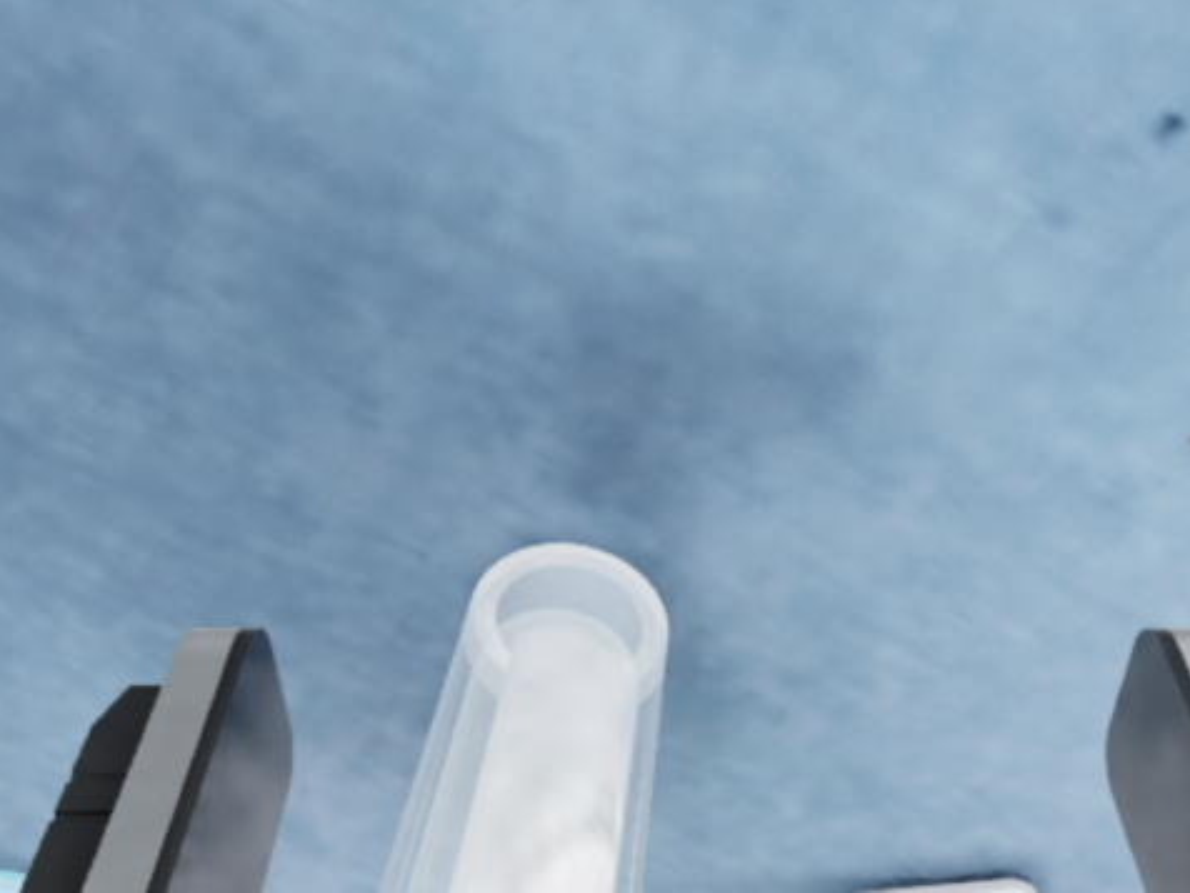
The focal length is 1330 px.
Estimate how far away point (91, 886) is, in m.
0.104
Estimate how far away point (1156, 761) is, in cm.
12.6
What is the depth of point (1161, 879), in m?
0.124
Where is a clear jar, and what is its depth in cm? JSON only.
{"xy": [541, 749], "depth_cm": 32.5}
